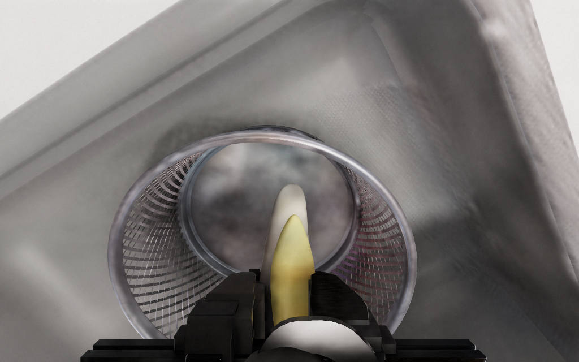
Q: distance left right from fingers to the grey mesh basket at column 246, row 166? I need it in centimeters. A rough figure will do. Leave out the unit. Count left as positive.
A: 2
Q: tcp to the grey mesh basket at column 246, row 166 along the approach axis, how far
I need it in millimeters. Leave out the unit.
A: 33
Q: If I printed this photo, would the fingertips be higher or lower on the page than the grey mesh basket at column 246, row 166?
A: lower
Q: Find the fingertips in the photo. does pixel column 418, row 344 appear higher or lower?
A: lower
